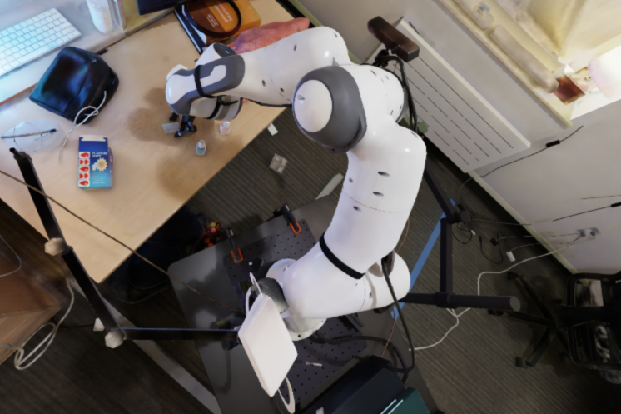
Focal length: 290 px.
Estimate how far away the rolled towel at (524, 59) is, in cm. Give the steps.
Real size ~ 50.7 cm
Opposite edges: (492, 29), (556, 89)
Apparent size = sqrt((556 - 492)**2 + (89 - 29)**2) = 88 px
Distance = focal length * real size / apparent size = 290 * 50.7 / 88 = 167.1 cm
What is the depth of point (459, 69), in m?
1.89
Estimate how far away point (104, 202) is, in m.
0.82
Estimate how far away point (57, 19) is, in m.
0.91
